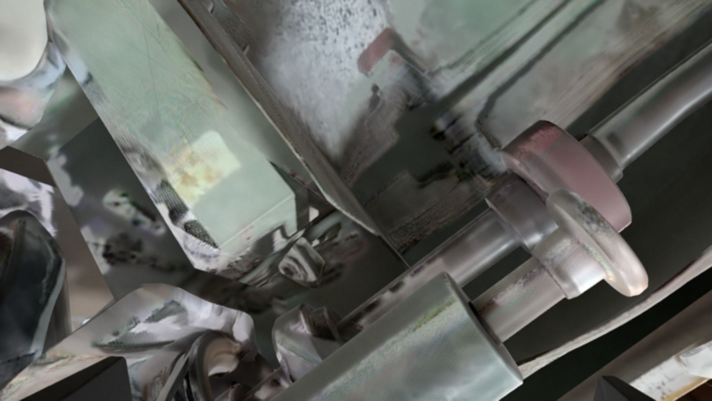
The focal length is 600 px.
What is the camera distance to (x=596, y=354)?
1.715 ft

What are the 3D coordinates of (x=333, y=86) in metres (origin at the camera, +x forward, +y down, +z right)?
(0.577, -0.109, -0.022)

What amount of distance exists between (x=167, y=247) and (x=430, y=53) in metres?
0.351

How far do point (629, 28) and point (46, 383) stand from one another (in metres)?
0.585

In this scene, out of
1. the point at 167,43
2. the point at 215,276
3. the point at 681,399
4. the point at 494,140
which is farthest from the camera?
the point at 215,276

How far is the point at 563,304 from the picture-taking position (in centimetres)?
52.4

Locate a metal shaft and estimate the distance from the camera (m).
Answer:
(551, 273), 0.222 m

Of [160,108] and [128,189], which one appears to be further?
[128,189]

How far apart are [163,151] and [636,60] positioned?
1.433 ft

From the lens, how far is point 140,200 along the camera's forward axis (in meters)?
0.686

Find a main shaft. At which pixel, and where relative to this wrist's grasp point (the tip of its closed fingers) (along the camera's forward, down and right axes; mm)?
(620, 140), offset (267, -75, 168)

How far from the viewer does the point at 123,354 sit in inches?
16.41

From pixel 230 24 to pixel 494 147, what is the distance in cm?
26.2

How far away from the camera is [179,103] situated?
50.7cm

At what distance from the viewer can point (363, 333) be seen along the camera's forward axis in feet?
0.776

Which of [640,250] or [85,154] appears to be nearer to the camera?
[640,250]

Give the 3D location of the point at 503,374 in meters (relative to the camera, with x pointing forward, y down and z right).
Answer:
(0.214, 0.062, 0.053)

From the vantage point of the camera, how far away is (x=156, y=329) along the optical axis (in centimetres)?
40.6

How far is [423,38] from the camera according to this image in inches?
23.60
